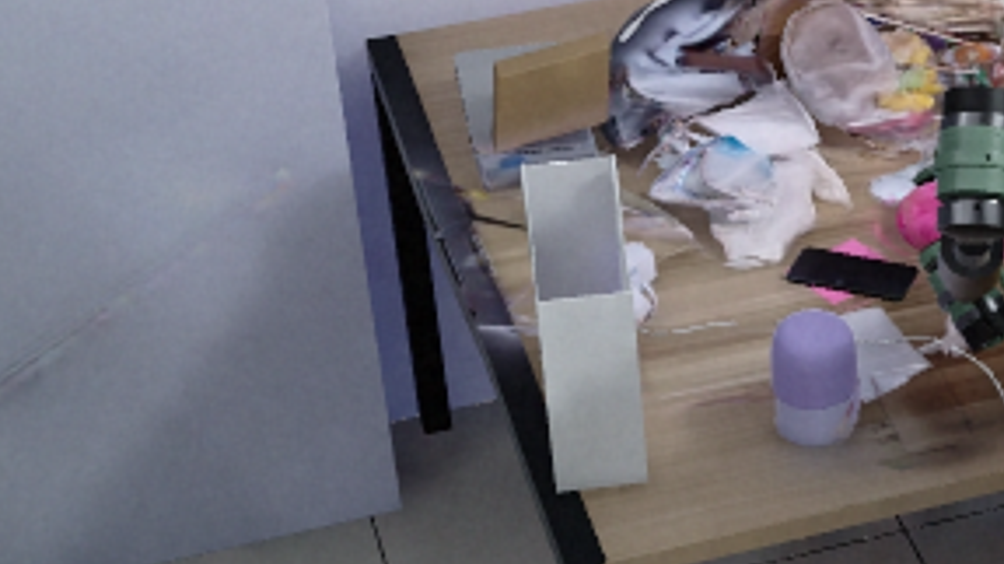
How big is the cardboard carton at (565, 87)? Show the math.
Real size ≈ 16.8 cm
Edges: (493, 107), (608, 76)
Apparent size = √((608 − 493)² + (107 − 76)²) = 119 px
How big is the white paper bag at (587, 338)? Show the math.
Real size ≈ 41.1 cm
Edges: (568, 161), (604, 486)
Apparent size = √((604 − 568)² + (486 − 161)²) = 327 px
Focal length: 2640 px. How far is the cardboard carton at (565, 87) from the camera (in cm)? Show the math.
Depth = focal length × real size ÷ apparent size = 2640 × 16.8 ÷ 119 = 372.7 cm
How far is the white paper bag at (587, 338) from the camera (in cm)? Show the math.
Depth = focal length × real size ÷ apparent size = 2640 × 41.1 ÷ 327 = 331.8 cm
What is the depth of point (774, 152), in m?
3.682
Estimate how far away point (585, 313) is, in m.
3.027
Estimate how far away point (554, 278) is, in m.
3.346
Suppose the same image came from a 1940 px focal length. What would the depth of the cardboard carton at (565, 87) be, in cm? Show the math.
Depth = focal length × real size ÷ apparent size = 1940 × 16.8 ÷ 119 = 273.9 cm
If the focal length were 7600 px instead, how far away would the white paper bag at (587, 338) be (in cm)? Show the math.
Depth = focal length × real size ÷ apparent size = 7600 × 41.1 ÷ 327 = 955.2 cm
